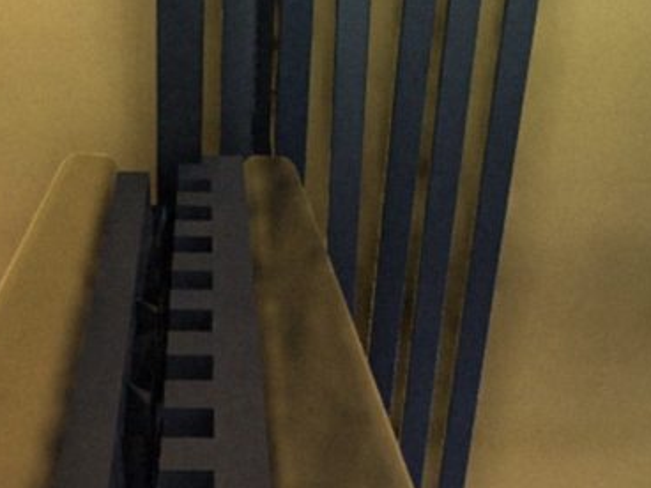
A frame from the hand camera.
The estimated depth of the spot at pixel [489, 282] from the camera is 103 mm.
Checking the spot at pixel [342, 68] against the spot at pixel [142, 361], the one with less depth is the spot at pixel [142, 361].
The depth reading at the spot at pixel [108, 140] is 95 mm.
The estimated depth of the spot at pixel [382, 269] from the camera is 101 mm.
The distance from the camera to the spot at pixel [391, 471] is 40 mm.
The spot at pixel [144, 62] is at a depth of 93 mm.
